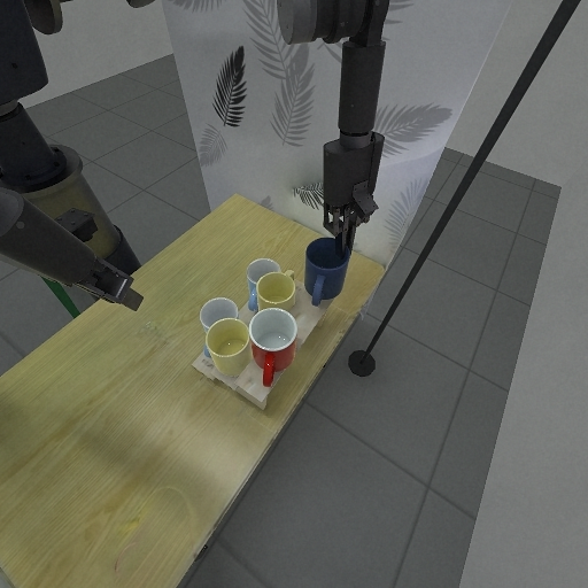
distance between the navy blue mug at (319, 263) and the wooden tiered shelf at (252, 374): 257 mm
the red mug at (272, 358) z-depth: 484 mm
closest between the wooden tiered shelf at (252, 374) and pixel (98, 252): the wooden tiered shelf at (252, 374)
the navy blue mug at (319, 263) observed depth: 624 mm
the red mug at (272, 358) distance from pixel (224, 302): 238 mm
lens-to-pixel (224, 302) distance: 671 mm
